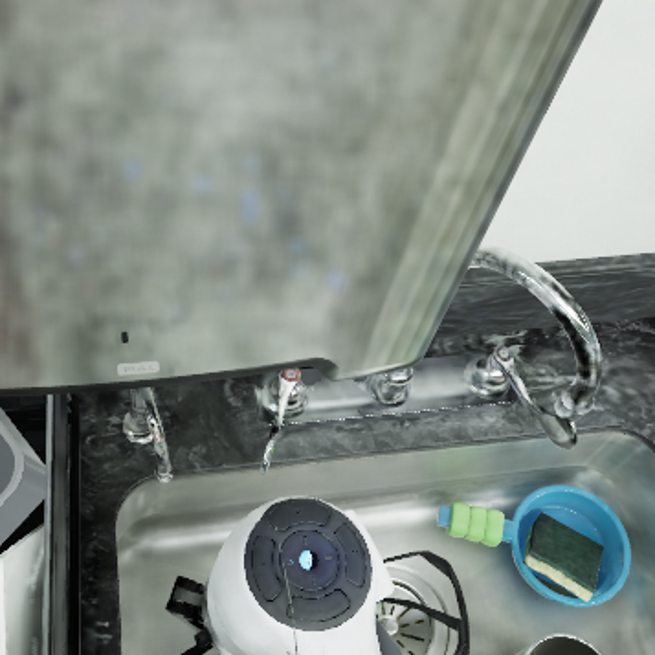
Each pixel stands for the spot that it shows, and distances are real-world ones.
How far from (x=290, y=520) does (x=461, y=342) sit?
1.562ft

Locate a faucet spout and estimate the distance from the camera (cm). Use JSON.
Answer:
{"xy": [593, 369], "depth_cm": 62.3}

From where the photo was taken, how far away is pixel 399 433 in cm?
86.8

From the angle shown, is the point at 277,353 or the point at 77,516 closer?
the point at 277,353

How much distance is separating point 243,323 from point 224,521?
555 millimetres

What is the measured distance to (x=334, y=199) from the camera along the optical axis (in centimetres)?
35.1

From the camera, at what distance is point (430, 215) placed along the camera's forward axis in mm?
384

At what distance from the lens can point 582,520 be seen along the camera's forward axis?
1001mm

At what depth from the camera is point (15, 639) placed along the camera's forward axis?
560mm

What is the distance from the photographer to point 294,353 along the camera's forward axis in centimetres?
46.8

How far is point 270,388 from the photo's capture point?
2.740ft

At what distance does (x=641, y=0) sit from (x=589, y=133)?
0.133 metres

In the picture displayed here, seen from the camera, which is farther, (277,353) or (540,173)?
(540,173)

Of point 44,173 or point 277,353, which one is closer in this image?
point 44,173

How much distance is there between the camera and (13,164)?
0.959 feet

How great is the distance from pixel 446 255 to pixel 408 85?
134 mm

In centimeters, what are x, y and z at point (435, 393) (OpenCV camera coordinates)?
(10.4, 6.2, 87.7)

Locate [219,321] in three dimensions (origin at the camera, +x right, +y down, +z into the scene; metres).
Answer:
(-0.052, -0.003, 0.418)
